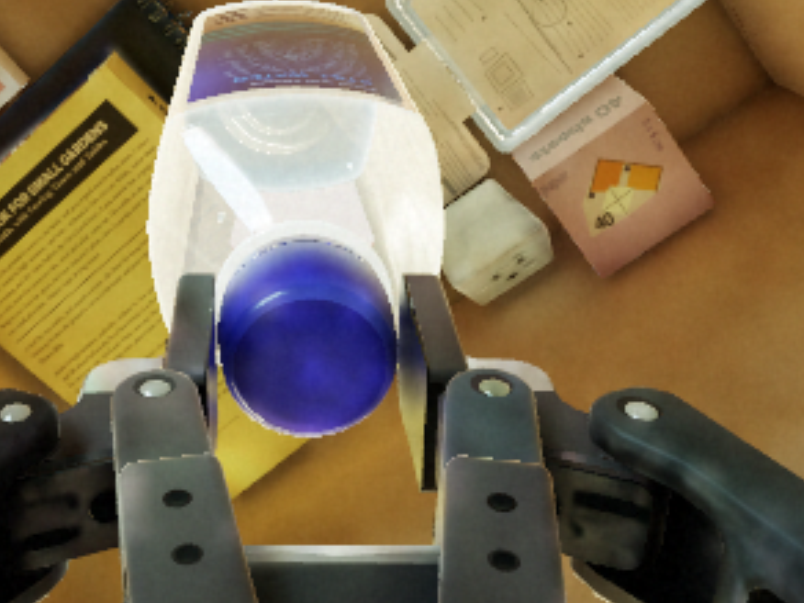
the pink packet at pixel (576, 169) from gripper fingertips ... 0.29 meters
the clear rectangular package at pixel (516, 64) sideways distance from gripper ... right: 0.11 meters
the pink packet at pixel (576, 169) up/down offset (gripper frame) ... down: 0.06 meters
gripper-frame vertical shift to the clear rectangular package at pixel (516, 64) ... down: 0.02 meters
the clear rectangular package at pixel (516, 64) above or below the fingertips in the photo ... above
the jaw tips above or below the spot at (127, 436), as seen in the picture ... above
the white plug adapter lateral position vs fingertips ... right: 0.10 meters
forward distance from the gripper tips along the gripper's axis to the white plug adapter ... 0.27 meters
